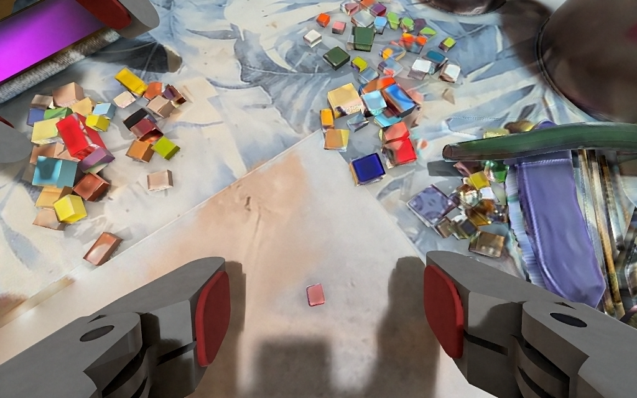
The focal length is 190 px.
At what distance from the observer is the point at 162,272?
0.138m

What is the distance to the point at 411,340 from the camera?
126mm

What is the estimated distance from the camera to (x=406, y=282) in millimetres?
135

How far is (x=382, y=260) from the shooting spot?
0.138 meters

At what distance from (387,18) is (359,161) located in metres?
0.155

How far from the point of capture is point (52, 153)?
6.24 inches

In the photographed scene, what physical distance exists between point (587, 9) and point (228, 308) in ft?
1.083

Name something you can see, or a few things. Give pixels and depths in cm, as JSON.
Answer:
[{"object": "glass tile", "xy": [480, 211], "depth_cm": 13.4}, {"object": "thin brown strip", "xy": [605, 245], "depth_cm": 13.2}, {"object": "green handled tile nippers", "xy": [554, 140], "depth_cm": 12.2}]

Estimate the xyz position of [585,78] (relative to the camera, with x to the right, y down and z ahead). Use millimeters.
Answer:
(216, -98, 154)

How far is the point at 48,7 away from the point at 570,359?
426 millimetres

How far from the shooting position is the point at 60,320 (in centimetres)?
13.2

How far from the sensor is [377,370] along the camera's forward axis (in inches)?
4.81

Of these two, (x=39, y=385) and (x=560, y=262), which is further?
(x=560, y=262)

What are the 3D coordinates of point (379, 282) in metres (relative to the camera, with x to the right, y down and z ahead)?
(0.043, 0.059, 0.135)

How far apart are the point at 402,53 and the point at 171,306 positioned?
244 millimetres

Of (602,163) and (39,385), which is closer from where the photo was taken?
(39,385)

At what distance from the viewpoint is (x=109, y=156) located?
158 mm

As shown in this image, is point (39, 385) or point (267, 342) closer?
point (39, 385)
